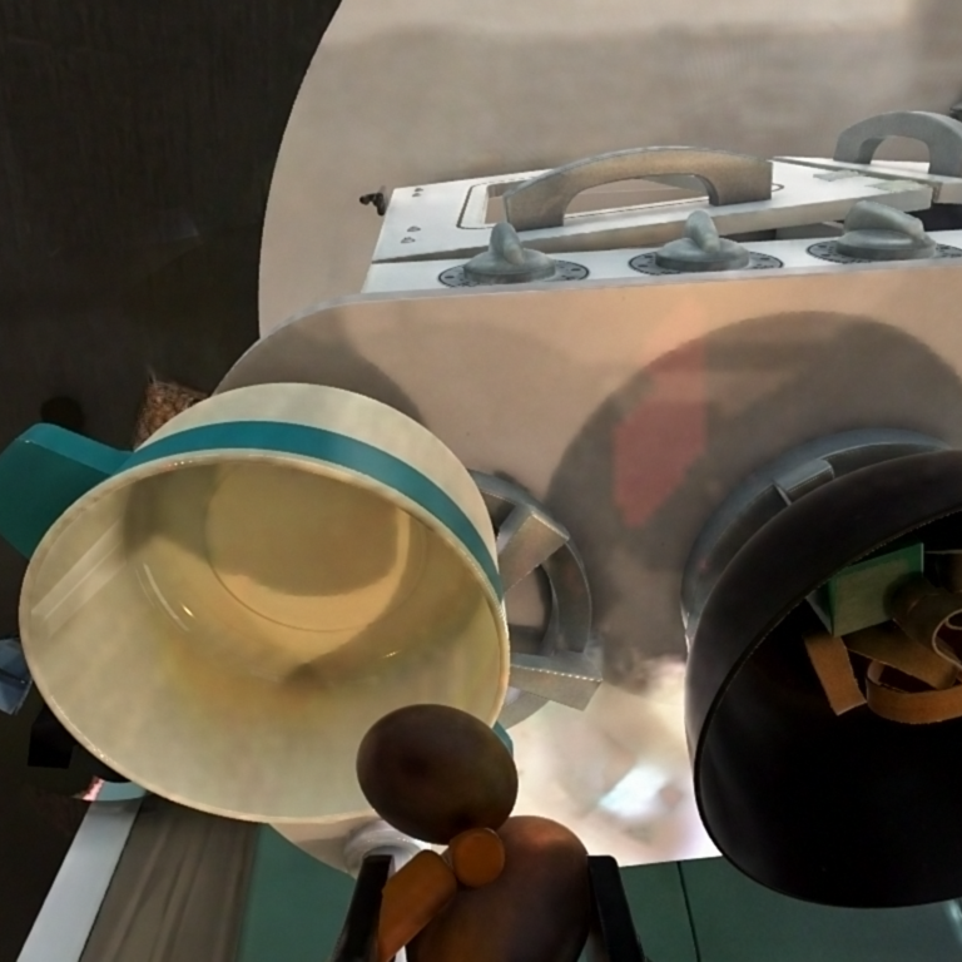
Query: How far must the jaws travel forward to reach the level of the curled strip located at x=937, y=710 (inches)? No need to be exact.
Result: 3 inches
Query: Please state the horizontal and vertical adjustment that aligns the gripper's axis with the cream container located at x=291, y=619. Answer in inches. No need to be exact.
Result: Left: 3 inches, up: 1 inch
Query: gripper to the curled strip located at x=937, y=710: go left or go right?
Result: Right
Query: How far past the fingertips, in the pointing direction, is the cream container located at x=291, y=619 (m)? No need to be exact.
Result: 0.10 metres
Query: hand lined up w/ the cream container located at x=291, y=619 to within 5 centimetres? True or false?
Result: False
